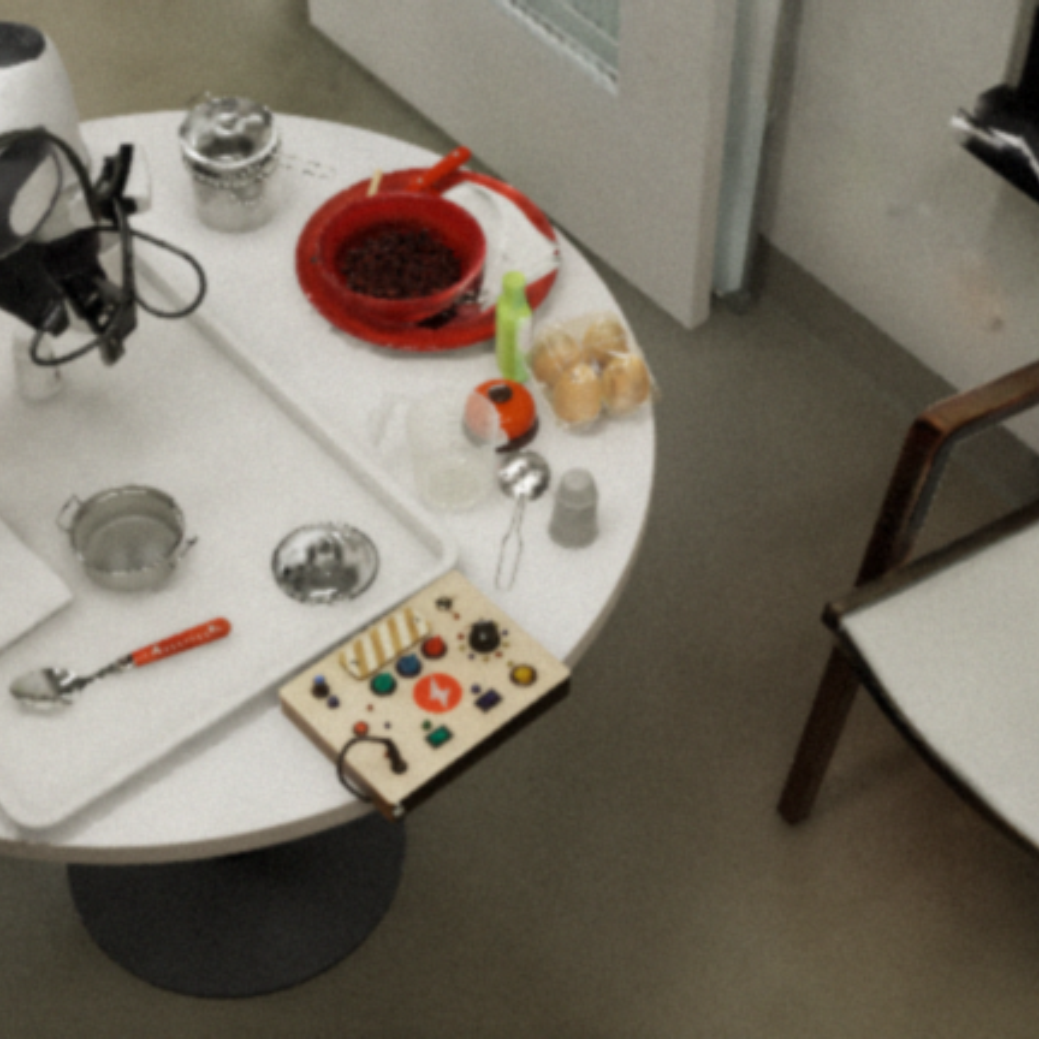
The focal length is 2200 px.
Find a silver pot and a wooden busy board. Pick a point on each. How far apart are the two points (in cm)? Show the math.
Silver pot: pixel (133, 539), depth ≈ 193.9 cm
Wooden busy board: pixel (436, 691), depth ≈ 180.3 cm
Difference in the image plane ≈ 29.6 cm
Depth difference = 193.9 - 180.3 = 13.6 cm
Distance = √(difference in the image plane² + depth difference²) = √(29.6² + 13.6²) = 32.6 cm
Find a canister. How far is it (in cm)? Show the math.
Position in the image: (222, 205)
Opposite edges: (193, 195), (281, 200)
Apparent span = √((281 - 193)² + (200 - 195)²) = 88 px
Actual span ≈ 8.8 cm
Depth = focal length × actual span / apparent span = 2200 × 8.8 / 88 = 220.0 cm
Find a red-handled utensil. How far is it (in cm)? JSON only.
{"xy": [66, 693], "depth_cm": 183.3}
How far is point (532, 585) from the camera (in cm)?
190.9
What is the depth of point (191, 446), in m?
2.013
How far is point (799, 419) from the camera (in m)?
3.030
